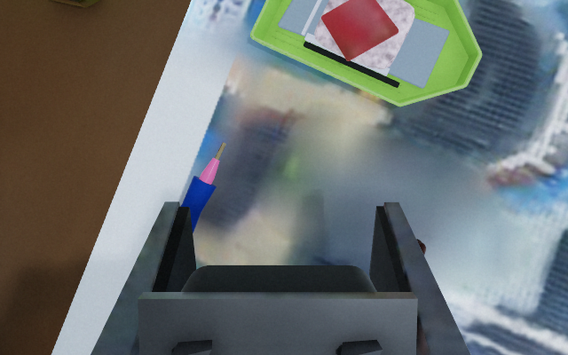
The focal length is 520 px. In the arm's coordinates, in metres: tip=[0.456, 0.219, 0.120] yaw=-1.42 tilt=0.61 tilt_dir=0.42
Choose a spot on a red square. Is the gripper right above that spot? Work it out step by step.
Red square: pixel (359, 25)
Where the gripper would land: (314, 228)
Offset right in the picture ~ 0.021 m
Offset up in the picture ~ 0.083 m
Picture right, in the arm's axes = (cos(yaw), sin(yaw)) = (cos(-1.42), sin(-1.42)) = (0.150, -0.989)
Picture up, in the arm's axes = (-sin(yaw), cos(yaw)) = (0.989, 0.150)
Move = offset right * picture right + offset up * picture up = 0.021 * (0.150, -0.989) + 0.083 * (0.989, 0.150) = (0.085, -0.008) m
Goal = tip + move = (0.456, 0.219) + (0.085, -0.008) = (0.541, 0.211) m
Distance to move = sqrt(0.085**2 + (-0.008)**2) = 0.085 m
Lined up (within 0.02 m)? 0.085 >= 0.02, so no
